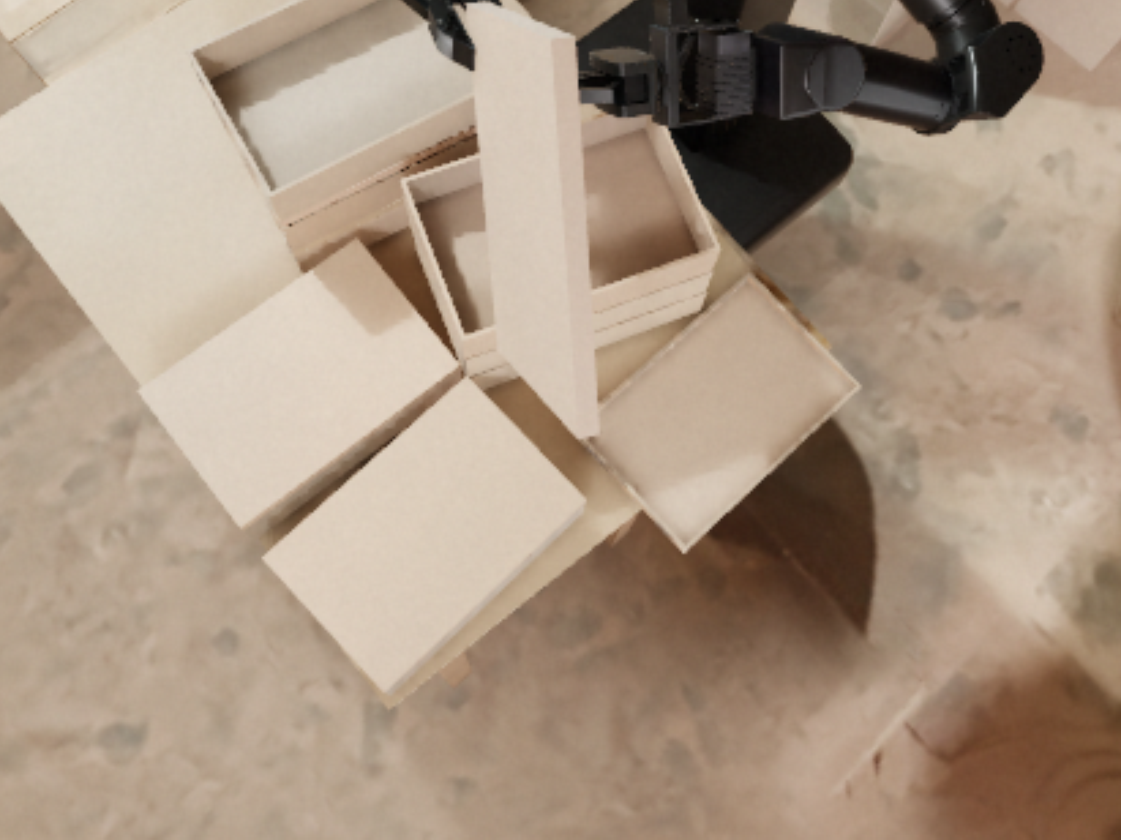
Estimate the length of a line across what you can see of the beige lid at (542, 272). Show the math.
Actual size ≈ 36.2 cm
Edges: (519, 13), (556, 414)
Apparent size = √((556 − 519)² + (414 − 13)²) = 403 px
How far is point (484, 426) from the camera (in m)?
1.781
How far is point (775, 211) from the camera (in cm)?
270.9
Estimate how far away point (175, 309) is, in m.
1.902
